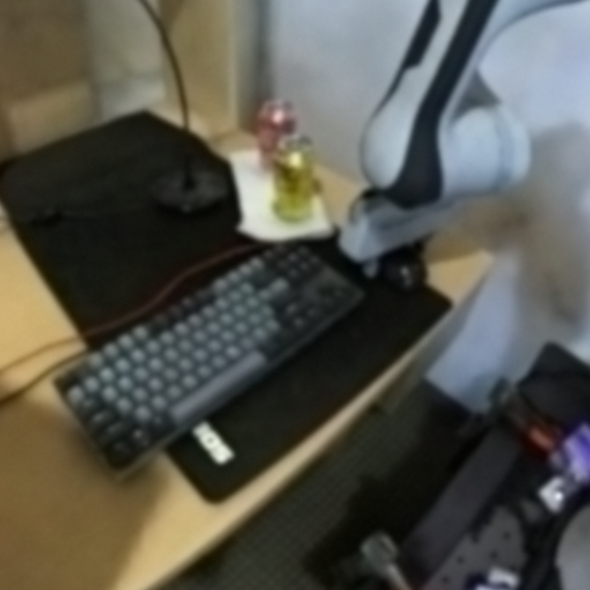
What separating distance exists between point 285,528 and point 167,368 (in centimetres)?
82.0

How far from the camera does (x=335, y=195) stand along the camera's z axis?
77.9 centimetres

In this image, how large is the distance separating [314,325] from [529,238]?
0.68 m

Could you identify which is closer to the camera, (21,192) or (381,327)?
(381,327)

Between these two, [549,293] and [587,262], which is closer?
[587,262]

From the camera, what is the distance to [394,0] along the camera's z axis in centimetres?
87.3

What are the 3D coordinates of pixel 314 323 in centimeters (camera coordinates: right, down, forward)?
(2.2, 3.3, 53.2)

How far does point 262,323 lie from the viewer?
52.3 cm

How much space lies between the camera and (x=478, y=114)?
0.39 metres

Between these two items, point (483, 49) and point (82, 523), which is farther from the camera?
point (82, 523)

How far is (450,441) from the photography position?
4.305ft

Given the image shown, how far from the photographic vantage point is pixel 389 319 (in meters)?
0.58

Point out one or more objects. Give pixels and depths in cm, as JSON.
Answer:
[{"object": "black gooseneck lamp", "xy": [195, 193], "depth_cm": 71.3}, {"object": "black desk mat", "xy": [359, 343], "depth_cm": 54.6}]

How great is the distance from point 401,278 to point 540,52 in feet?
1.85

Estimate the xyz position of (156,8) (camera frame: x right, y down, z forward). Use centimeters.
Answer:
(-30.5, -66.0, 90.3)

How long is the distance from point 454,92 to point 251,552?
3.599ft

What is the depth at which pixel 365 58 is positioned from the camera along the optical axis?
100.8 cm

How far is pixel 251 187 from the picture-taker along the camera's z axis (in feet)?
2.52
